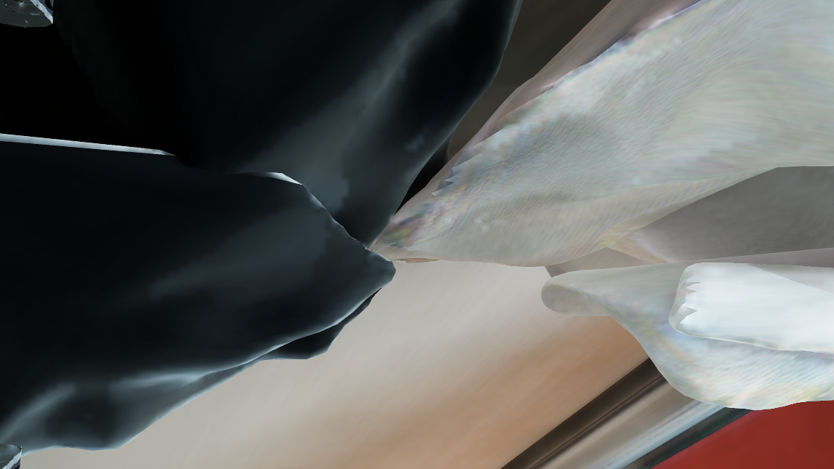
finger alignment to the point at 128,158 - right by 15 mm, up by 17 mm
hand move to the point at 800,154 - right by 186 mm, up by 24 mm, forward by 100 mm
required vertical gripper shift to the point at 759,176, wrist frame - up by 22 mm
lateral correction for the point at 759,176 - right by 190 mm
